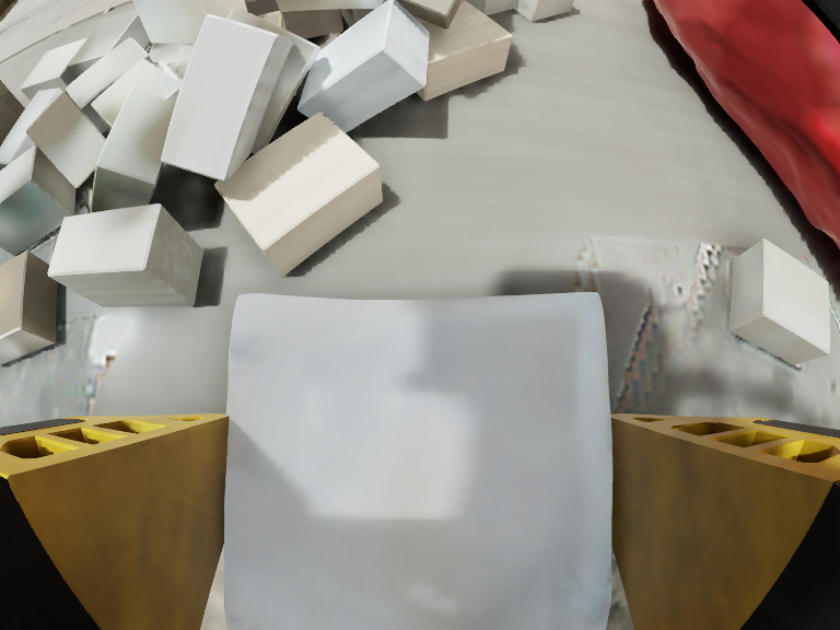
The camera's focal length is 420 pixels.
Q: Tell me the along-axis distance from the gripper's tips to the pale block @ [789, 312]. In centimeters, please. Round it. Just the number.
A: 1
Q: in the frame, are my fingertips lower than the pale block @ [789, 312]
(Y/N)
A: Y
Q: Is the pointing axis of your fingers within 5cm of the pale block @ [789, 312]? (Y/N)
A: N
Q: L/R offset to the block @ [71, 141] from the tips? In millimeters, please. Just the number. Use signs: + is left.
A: +104
